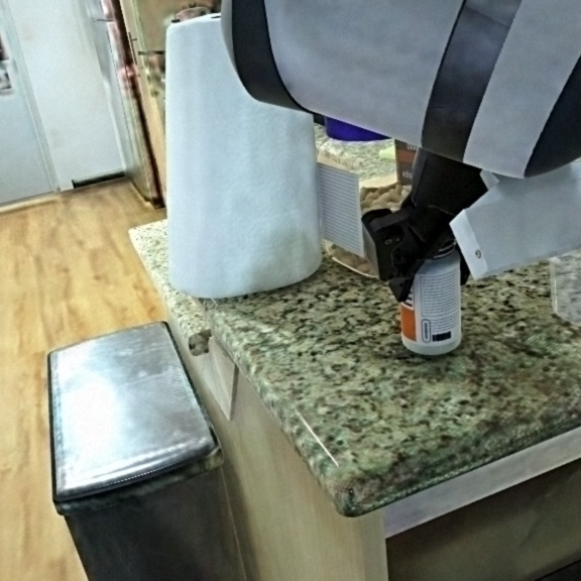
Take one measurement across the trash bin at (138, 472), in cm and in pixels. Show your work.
Real size ≈ 25.9 cm
Opposite edges: (51, 478), (221, 447)
Size in the image = √((221 - 51)² + (478 - 447)²) = 173 px
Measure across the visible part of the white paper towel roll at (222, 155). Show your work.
Real size ≈ 16.1 cm
Opposite edges: (166, 157), (316, 152)
Size in the image = √((316 - 166)² + (157 - 152)²) = 150 px
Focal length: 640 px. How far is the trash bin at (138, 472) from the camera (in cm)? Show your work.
Depth = focal length × real size / size in the image = 640 × 25.9 / 173 = 95.8 cm
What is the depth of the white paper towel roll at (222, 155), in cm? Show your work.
Depth = focal length × real size / size in the image = 640 × 16.1 / 150 = 68.7 cm
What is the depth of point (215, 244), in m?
0.68
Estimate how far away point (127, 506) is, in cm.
95.3
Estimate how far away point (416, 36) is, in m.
0.25
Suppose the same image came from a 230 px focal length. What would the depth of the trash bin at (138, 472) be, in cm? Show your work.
Depth = focal length × real size / size in the image = 230 × 25.9 / 173 = 34.4 cm
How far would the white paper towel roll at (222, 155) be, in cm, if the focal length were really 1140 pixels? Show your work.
Depth = focal length × real size / size in the image = 1140 × 16.1 / 150 = 122.4 cm
